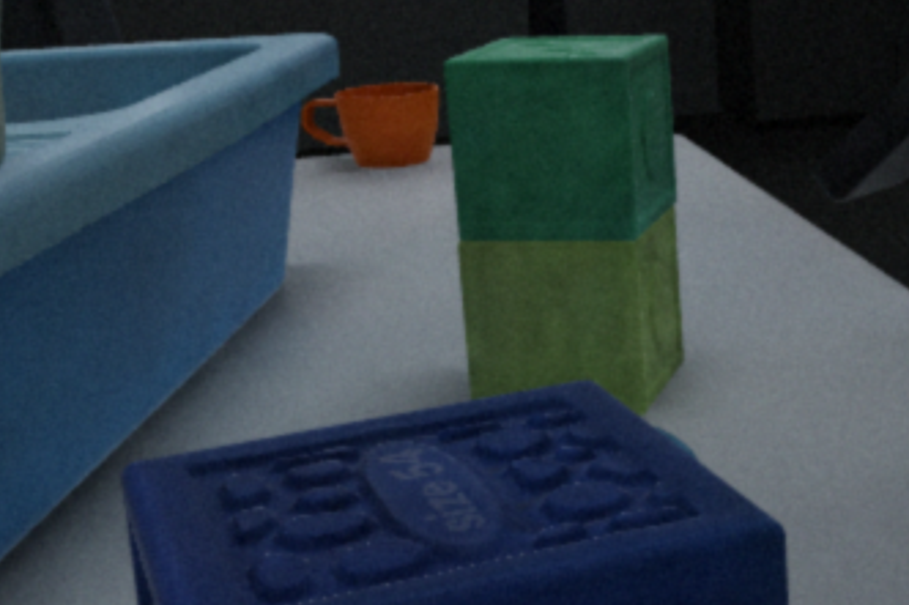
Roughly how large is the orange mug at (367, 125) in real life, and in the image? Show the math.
Physical size ≈ 7.7 cm
Edges: (303, 125), (438, 125)
Size in the image = 438 - 303 = 135 px
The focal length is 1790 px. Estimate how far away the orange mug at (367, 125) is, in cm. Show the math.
Distance = focal length * physical size / size in the image = 1790 * 7.7 / 135 = 102.1 cm
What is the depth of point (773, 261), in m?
0.710
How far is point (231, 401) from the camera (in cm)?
56.5
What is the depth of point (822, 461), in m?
0.485
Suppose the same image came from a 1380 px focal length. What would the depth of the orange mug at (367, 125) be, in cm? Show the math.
Distance = focal length * physical size / size in the image = 1380 * 7.7 / 135 = 78.7 cm
